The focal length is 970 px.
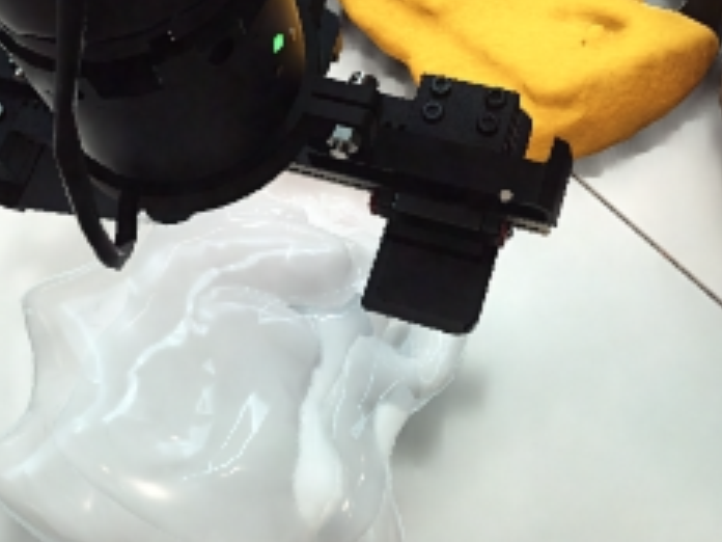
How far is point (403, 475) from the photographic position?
32.7 cm

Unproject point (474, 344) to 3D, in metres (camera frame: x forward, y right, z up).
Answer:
(0.360, 0.041, -0.026)

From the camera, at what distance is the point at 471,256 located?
23.0cm

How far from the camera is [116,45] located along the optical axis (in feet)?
0.51

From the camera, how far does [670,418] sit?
1.148 ft

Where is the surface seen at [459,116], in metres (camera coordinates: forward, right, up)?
(0.227, 0.023, 0.036)

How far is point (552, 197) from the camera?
0.701 ft

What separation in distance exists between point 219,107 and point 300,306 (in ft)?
0.37

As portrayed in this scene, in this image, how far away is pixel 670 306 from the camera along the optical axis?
379 mm

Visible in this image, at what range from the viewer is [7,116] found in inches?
9.39

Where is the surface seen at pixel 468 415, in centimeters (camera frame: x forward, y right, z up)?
(34.3, 3.6, -4.9)

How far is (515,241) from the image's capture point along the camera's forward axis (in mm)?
391

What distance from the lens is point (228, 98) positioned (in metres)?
0.18

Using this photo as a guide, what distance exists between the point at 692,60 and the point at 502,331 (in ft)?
0.52

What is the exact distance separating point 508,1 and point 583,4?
0.03 metres
